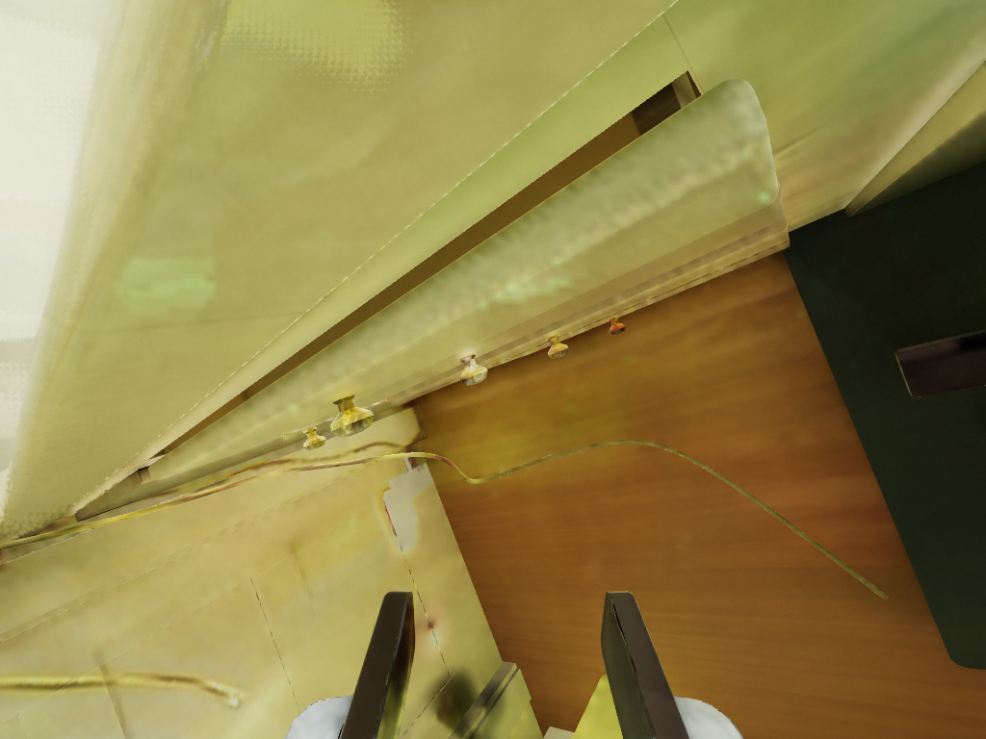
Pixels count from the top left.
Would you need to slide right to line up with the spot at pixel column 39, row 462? no
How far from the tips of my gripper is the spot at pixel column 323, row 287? 10.0 centimeters
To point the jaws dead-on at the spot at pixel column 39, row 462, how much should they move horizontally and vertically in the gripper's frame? left 18.1 centimeters and up 1.5 centimeters
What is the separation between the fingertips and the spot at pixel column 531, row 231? 10.7 centimeters
